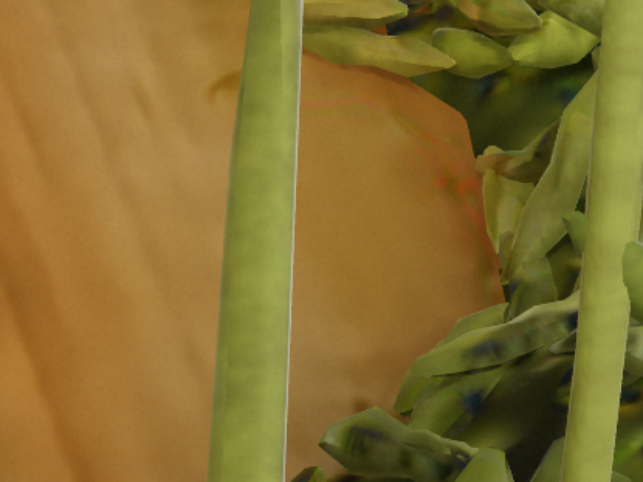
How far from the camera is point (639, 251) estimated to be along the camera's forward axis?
1.604ft

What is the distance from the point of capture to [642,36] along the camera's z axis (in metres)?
0.495

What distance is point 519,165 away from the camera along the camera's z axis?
24.97 inches

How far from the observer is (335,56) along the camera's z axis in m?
0.662

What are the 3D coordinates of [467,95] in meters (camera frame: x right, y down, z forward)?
(0.030, -0.030, 0.659)

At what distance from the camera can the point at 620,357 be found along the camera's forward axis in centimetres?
48.8

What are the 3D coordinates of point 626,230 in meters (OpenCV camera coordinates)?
(0.046, -0.002, 0.488)

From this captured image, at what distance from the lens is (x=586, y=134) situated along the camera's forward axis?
2.020 feet

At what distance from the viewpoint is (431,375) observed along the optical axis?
585 millimetres

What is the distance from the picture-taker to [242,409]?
0.480 meters

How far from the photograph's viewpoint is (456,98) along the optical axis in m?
0.661
